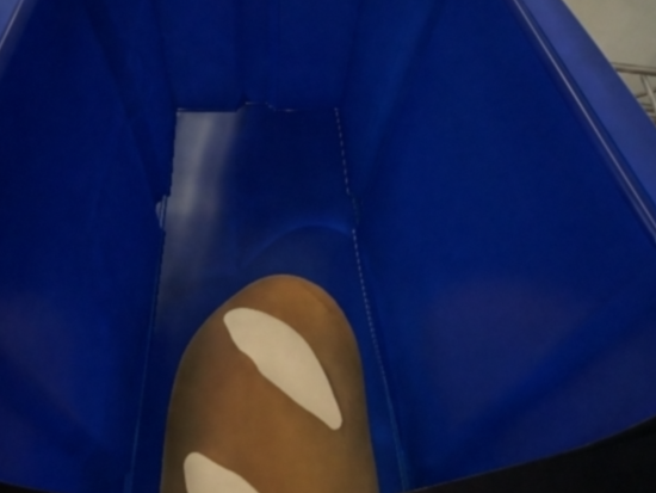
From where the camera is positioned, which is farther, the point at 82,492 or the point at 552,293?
the point at 82,492

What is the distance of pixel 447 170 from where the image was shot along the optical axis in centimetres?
15.7

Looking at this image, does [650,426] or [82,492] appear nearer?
[650,426]

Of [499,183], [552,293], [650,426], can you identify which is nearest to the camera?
[650,426]

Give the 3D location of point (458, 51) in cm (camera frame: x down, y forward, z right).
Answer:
(-5.5, 15.6, 3.6)

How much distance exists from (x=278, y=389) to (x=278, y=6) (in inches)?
7.86

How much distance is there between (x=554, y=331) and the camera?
10.8 cm

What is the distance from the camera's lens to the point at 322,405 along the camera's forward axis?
0.457 ft

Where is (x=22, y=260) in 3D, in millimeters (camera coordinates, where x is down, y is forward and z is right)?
(3, 98, -65)

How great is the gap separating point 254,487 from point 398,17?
174mm

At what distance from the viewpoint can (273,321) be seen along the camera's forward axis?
0.502ft

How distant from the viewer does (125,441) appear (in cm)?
15.7

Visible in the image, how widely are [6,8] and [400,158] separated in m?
0.131

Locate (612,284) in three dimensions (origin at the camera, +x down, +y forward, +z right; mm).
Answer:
(7, 94, 48)

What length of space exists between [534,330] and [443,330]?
0.139ft

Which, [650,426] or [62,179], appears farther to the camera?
[62,179]

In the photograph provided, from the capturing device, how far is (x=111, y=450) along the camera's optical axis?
0.143 meters

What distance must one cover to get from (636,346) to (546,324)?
0.017 meters

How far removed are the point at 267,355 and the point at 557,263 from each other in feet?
0.256

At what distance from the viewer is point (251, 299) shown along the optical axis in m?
0.163

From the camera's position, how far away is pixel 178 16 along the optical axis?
9.91 inches

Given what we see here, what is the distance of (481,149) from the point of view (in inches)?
5.51

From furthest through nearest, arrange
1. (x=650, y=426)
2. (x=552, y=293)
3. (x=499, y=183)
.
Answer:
(x=499, y=183) > (x=552, y=293) > (x=650, y=426)
